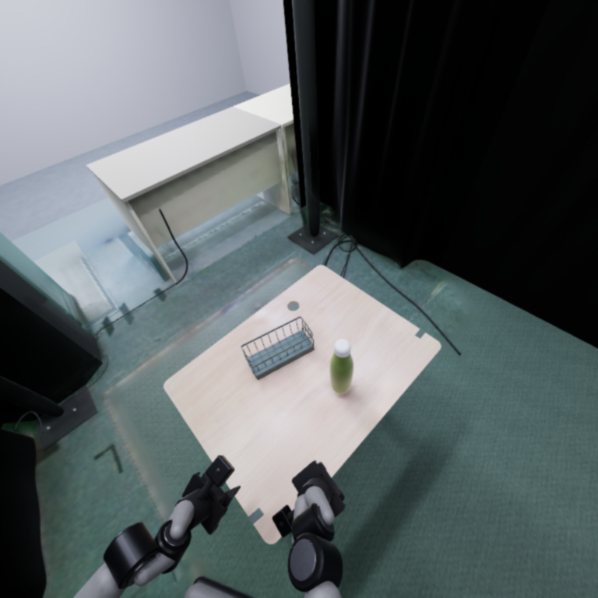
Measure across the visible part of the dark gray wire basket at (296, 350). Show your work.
Physical size ≈ 13.2 cm
Edges: (271, 330), (288, 363)
Size in the image = sqrt((288 - 271)^2 + (363 - 330)^2) = 37 px
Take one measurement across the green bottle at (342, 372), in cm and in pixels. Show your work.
Physical size ≈ 6.8 cm
Edges: (329, 372), (353, 372)
Size in the image = 353 - 329 = 24 px
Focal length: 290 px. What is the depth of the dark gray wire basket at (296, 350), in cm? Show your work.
Distance = focal length * physical size / size in the image = 290 * 13.2 / 37 = 103.5 cm
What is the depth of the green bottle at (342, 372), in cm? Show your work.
Distance = focal length * physical size / size in the image = 290 * 6.8 / 24 = 82.2 cm
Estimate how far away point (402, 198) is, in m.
1.868
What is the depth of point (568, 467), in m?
1.338
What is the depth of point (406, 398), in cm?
158.9
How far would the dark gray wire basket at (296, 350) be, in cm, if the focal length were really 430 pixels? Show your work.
Distance = focal length * physical size / size in the image = 430 * 13.2 / 37 = 153.4 cm
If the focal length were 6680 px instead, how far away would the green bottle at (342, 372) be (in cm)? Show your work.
Distance = focal length * physical size / size in the image = 6680 * 6.8 / 24 = 1892.7 cm
